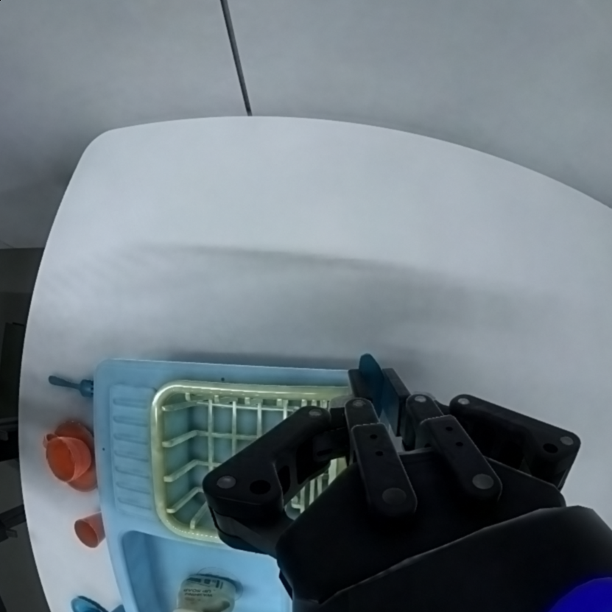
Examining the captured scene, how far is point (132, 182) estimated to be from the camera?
392mm

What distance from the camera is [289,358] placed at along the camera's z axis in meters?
0.335

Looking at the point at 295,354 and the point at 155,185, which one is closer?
the point at 295,354

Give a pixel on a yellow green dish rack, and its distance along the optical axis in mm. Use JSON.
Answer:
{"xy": [160, 482], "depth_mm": 207}

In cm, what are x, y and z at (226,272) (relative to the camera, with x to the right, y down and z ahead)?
(-9.4, -4.1, 35.7)

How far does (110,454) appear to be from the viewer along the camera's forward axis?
8.59 inches

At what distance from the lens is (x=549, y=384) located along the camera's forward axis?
32.1cm

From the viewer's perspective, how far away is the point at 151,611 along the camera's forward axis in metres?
0.198

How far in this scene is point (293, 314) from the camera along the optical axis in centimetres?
34.6

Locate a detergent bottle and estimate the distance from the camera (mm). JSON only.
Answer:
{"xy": [195, 597], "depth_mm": 198}

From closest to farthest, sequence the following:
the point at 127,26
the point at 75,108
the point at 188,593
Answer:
the point at 188,593 → the point at 127,26 → the point at 75,108

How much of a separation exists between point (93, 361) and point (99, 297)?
86 millimetres

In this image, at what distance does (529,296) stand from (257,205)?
1.266ft

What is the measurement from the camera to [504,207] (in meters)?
0.377

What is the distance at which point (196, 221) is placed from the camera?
373 millimetres

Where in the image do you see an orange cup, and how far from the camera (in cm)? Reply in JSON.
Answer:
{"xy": [62, 454], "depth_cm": 28.9}

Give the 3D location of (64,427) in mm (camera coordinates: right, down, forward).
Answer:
(-333, 160, 309)

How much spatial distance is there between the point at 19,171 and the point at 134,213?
55.9 cm

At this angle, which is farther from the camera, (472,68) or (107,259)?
(107,259)

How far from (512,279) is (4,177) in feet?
3.824
